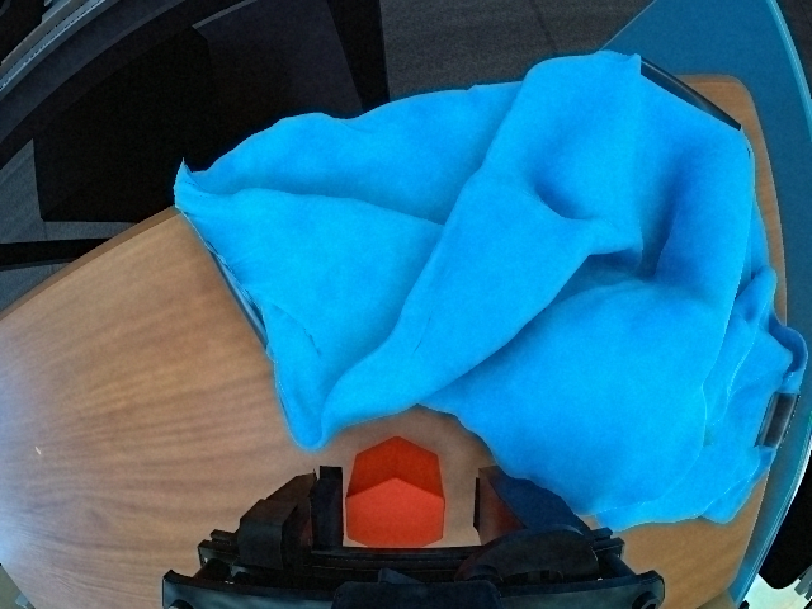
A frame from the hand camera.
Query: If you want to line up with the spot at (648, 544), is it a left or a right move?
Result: Pretty sure it's right.
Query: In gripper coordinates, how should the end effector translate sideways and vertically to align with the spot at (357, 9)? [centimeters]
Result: Move the gripper 2.9 cm left and 23.2 cm up.
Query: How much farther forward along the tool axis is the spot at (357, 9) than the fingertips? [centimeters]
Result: 3.1 cm in the pointing direction.
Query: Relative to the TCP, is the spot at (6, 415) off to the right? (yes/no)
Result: no
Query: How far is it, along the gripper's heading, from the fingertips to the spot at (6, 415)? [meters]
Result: Still 0.019 m.
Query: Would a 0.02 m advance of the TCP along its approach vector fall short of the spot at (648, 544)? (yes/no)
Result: yes
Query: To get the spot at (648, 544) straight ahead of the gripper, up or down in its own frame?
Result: You'd move down.
